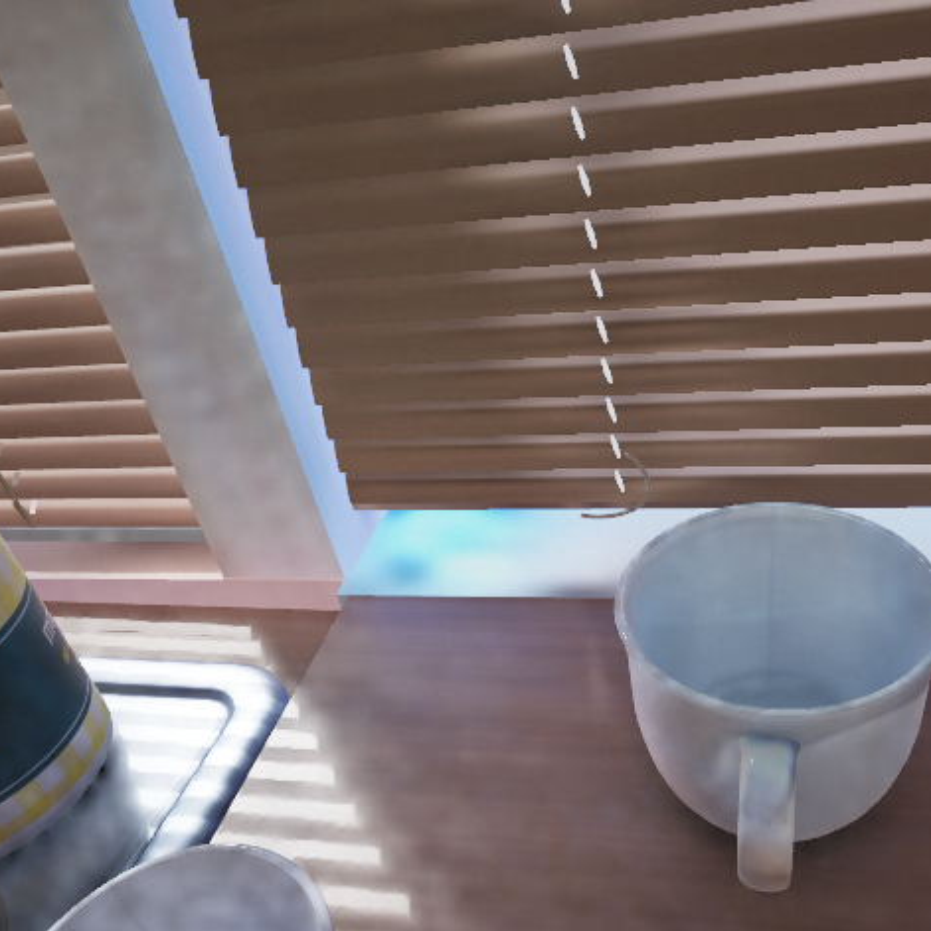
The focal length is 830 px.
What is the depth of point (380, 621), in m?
0.418
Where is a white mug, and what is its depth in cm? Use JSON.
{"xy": [710, 623], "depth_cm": 33.3}
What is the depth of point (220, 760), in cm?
35.3
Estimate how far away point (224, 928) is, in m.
0.227
